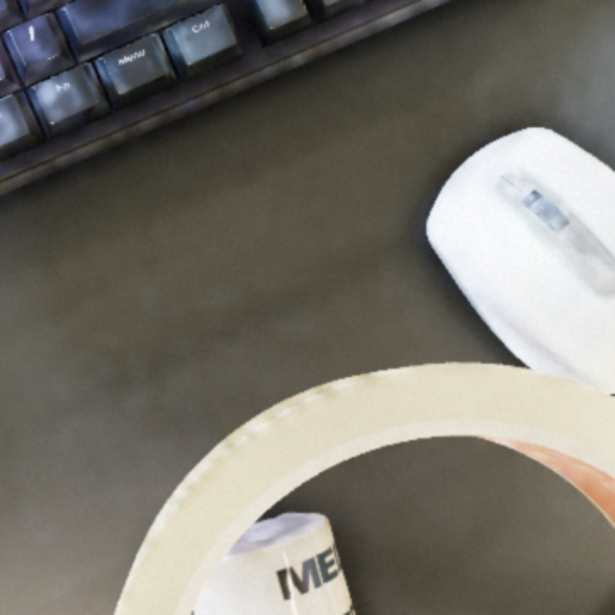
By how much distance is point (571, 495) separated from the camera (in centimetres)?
40.3

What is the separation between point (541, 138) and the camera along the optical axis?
1.294 feet

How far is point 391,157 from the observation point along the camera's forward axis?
0.405m

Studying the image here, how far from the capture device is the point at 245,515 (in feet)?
0.466

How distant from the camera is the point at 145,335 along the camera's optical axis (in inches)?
15.46

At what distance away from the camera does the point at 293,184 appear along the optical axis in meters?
0.401

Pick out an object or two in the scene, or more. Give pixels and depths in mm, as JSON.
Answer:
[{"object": "white computer mouse", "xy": [532, 209], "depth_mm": 379}]

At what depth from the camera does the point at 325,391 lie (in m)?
0.144

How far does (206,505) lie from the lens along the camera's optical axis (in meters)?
0.142

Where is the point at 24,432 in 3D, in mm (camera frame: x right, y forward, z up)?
(-99, 386, -43)

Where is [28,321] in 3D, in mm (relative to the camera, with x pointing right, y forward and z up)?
(-98, 389, -5)
